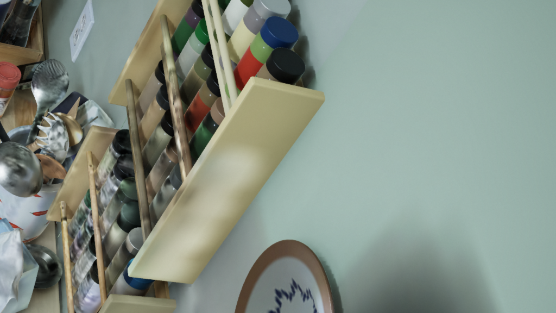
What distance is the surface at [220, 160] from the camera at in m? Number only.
1.2
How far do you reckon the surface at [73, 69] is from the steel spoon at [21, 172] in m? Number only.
0.5
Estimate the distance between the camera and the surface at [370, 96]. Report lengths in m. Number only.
1.1
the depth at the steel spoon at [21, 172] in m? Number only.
1.6
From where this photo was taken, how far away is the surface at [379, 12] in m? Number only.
1.1
